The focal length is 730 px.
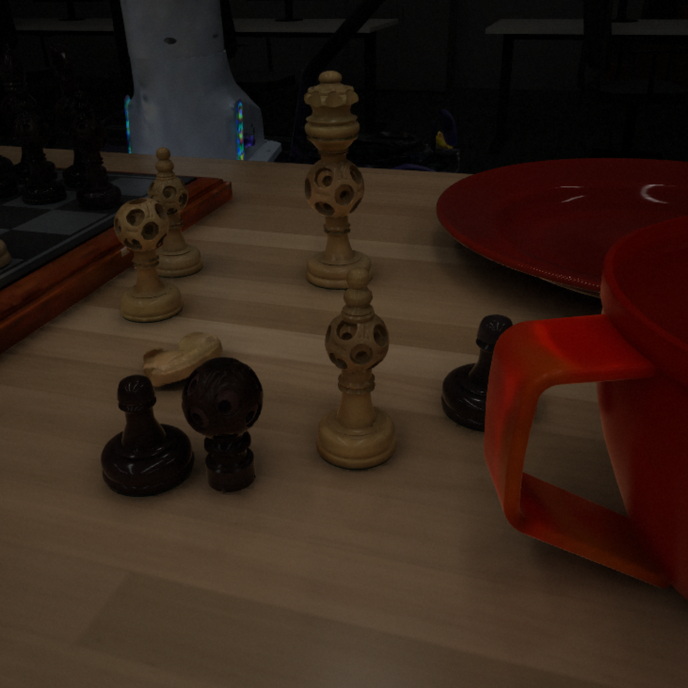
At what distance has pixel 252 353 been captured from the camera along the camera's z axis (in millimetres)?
324

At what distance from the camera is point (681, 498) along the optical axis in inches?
6.59

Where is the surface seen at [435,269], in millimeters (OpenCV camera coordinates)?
(51, -42, 408)

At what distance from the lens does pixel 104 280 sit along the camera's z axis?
1.296 ft

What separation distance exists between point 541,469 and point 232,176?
1.384 ft

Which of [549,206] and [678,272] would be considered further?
[549,206]

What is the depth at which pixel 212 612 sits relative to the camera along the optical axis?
7.67 inches

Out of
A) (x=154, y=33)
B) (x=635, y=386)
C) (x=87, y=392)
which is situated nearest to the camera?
(x=635, y=386)

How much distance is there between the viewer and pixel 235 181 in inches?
22.90

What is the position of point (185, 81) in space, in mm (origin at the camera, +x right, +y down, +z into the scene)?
(-176, -292, 807)

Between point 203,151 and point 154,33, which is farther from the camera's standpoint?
point 203,151

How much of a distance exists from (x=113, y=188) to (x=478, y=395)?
0.295 metres

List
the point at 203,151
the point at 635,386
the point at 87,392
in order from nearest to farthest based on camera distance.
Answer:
the point at 635,386 < the point at 87,392 < the point at 203,151

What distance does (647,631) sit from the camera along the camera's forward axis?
18.8 cm

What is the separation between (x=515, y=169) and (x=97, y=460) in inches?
14.40

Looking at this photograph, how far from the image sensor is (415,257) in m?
0.426

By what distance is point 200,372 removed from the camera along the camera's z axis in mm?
222

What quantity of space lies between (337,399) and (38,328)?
0.158 m

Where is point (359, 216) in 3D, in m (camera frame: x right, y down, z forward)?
(0.010, -0.088, 0.497)

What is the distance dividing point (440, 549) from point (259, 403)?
2.77 inches

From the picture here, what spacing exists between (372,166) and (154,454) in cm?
70.6

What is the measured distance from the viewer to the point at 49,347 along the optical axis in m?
0.332

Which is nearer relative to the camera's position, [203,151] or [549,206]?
[549,206]
